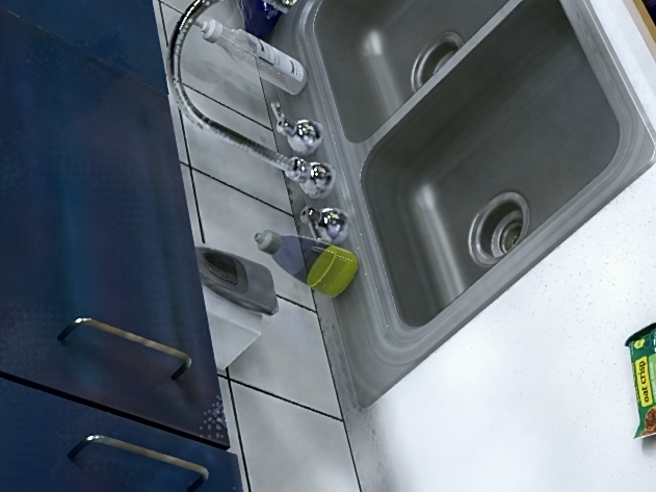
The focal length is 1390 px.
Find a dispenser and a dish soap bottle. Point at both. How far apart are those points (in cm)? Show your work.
Dispenser: pixel (229, 273), depth ≈ 174.0 cm
Dish soap bottle: pixel (340, 268), depth ≈ 198.8 cm
Difference across the image ≈ 12.4 cm
Depth difference = 198.8 - 174.0 = 24.8 cm
Total distance = sqrt(difference across the image^2 + depth difference^2) = sqrt(12.4^2 + 24.8^2) = 27.7 cm
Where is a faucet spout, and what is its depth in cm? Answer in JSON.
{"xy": [173, 45], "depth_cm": 192.2}
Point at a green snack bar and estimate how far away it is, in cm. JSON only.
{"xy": [651, 414], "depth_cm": 152.1}
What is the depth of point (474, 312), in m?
1.804
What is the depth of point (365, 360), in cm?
193.1
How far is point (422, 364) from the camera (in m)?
1.850
